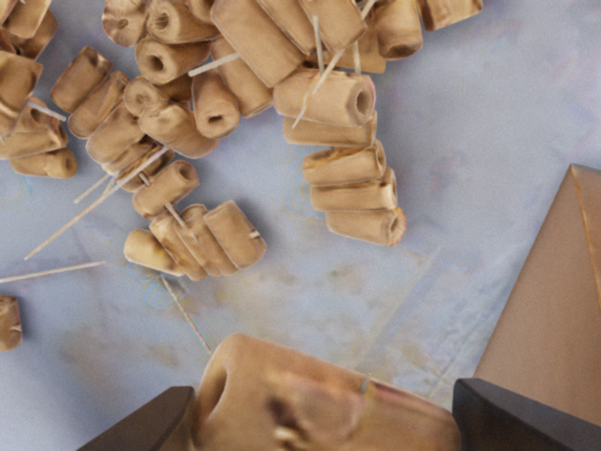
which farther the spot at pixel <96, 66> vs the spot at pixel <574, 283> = the spot at pixel <96, 66>
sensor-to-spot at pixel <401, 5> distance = 25 cm
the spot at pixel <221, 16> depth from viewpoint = 26 cm
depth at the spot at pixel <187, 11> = 28 cm
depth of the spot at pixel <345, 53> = 28 cm
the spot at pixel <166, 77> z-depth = 29 cm
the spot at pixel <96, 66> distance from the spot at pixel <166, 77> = 7 cm
